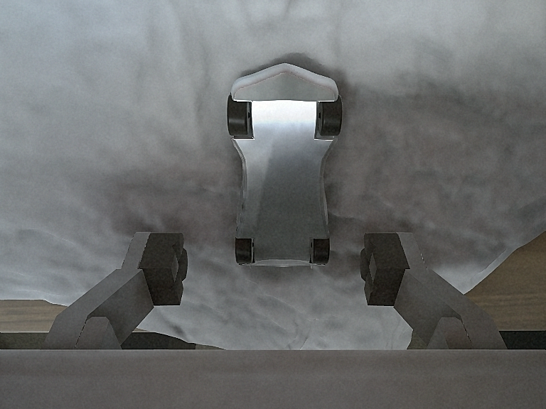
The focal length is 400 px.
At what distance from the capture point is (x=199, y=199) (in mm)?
138

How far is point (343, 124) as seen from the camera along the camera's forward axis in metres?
0.119

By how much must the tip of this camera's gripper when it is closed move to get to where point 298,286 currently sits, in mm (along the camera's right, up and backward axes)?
(10, -21, -33)

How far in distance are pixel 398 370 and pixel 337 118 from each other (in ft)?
0.200

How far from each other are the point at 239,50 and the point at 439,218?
8.9cm

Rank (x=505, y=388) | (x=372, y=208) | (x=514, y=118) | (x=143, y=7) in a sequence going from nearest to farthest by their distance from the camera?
(x=505, y=388) < (x=143, y=7) < (x=514, y=118) < (x=372, y=208)

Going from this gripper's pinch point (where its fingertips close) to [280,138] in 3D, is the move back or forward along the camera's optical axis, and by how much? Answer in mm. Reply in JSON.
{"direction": "back", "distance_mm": 26}

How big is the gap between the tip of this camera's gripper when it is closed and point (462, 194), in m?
0.067

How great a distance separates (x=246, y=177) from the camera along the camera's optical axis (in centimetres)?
11.6

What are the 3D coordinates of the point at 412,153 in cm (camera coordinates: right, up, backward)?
(4.4, 1.6, -12.7)

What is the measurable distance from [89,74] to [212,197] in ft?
0.173

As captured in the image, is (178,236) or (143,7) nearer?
(143,7)

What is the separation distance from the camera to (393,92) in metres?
0.114

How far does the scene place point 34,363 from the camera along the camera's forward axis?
8.4cm

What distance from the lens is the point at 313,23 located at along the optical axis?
0.341ft

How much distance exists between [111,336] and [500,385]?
89 mm

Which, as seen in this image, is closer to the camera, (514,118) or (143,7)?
(143,7)

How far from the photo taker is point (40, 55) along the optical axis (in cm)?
10.4

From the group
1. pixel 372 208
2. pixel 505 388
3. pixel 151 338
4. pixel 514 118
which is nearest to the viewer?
pixel 505 388

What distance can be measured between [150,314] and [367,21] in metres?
0.144

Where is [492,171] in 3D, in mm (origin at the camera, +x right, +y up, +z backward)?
(69, 10, -128)

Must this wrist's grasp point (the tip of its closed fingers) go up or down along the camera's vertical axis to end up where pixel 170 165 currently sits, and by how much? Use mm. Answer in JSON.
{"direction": "up", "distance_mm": 25}

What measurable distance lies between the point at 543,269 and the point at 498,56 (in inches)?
4.08

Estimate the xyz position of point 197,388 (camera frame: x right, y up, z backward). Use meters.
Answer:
(-0.015, -0.036, -0.080)

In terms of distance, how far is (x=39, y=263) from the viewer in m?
0.153

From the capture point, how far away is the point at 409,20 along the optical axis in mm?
102

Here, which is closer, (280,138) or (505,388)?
(505,388)
